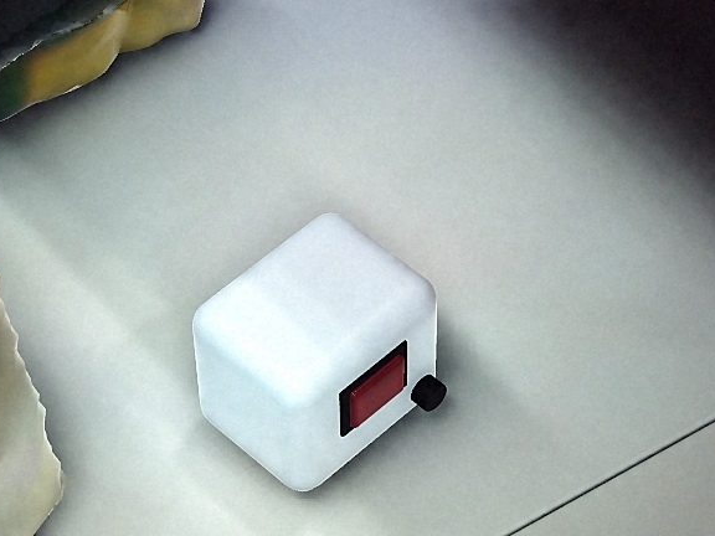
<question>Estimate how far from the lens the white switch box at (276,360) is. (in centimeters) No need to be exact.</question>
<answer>47 cm.</answer>
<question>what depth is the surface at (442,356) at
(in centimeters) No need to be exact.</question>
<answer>52 cm.</answer>
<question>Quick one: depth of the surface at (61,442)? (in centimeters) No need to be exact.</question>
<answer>51 cm.</answer>
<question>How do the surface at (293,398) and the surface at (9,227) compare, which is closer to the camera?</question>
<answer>The surface at (293,398).</answer>
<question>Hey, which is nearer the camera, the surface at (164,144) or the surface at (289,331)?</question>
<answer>The surface at (289,331).</answer>
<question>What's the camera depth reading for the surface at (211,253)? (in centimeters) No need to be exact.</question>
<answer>54 cm.</answer>
